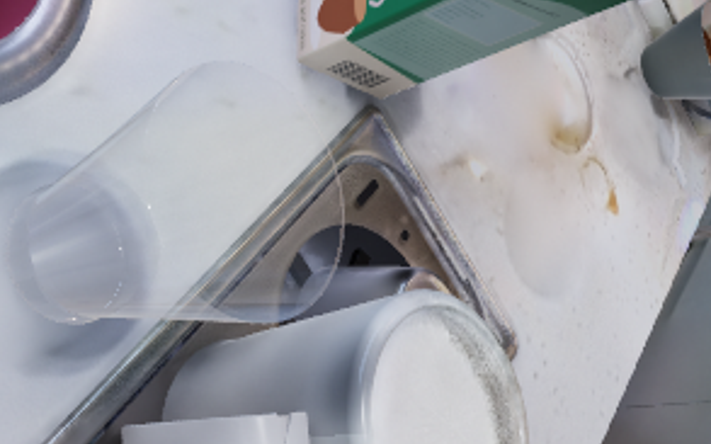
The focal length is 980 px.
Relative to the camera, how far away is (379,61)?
0.476m

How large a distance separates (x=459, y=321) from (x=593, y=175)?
13.63 inches

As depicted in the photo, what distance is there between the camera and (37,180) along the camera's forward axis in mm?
353

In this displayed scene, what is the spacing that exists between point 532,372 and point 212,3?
10.83 inches

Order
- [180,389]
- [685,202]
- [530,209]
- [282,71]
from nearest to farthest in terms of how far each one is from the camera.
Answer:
[180,389]
[282,71]
[530,209]
[685,202]

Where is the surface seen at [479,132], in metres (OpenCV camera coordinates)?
(0.069, -0.052, 0.582)

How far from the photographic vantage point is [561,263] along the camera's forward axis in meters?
0.616

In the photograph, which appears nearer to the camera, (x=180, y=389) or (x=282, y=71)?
(x=180, y=389)

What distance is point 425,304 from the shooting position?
1.101 ft

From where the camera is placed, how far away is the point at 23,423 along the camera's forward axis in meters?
0.328

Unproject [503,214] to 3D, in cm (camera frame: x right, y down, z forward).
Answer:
(8.3, -0.4, 58.1)

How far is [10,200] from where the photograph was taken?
343 mm

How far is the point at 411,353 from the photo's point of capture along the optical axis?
1.071ft

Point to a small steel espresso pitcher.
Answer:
(697,59)

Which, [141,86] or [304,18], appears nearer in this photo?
[141,86]

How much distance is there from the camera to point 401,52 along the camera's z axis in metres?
0.467

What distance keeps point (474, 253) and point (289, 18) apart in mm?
167

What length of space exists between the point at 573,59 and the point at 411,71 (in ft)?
0.763
